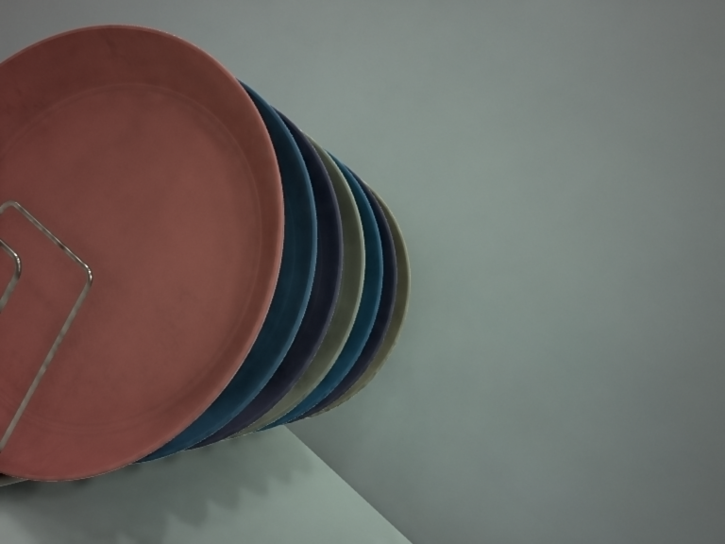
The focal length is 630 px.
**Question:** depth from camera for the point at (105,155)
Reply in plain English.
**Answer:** 301 millimetres, roughly.

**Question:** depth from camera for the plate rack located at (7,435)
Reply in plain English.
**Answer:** 257 millimetres, roughly.

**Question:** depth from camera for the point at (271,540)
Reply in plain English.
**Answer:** 361 millimetres, roughly.

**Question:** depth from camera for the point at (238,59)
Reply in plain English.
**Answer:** 631 millimetres, roughly.

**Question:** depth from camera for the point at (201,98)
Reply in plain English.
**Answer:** 290 millimetres, roughly.

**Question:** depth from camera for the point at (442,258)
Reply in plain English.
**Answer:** 530 millimetres, roughly.

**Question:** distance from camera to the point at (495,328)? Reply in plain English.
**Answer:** It's about 506 millimetres away.

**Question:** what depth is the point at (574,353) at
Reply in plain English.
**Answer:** The point at (574,353) sits about 483 millimetres away.

